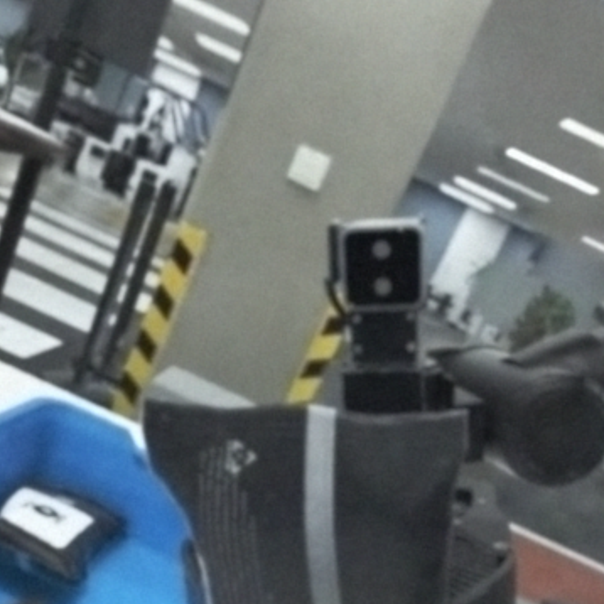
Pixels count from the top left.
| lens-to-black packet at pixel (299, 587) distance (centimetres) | 18 |
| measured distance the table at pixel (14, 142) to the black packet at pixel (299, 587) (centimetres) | 140 |
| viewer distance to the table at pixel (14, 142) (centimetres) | 140 |
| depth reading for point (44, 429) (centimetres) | 53 |
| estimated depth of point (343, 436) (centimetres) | 17 |
